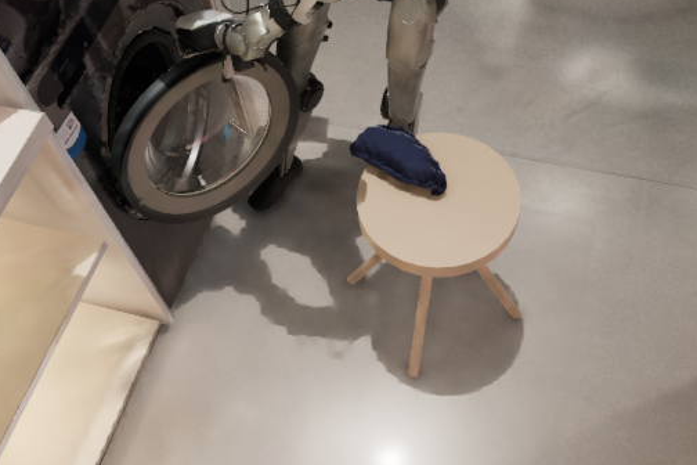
The stool — depth?
Options: 2.26 m | 3.36 m | 1.52 m

1.52 m

Actual length of the dark blue clothes, please.
Options: 0.20 m | 0.32 m

0.20 m

Which of the washing machine panel @ (47, 90) and the dark blue clothes is at the greater distance from the camera?
Options: the washing machine panel | the dark blue clothes

the dark blue clothes

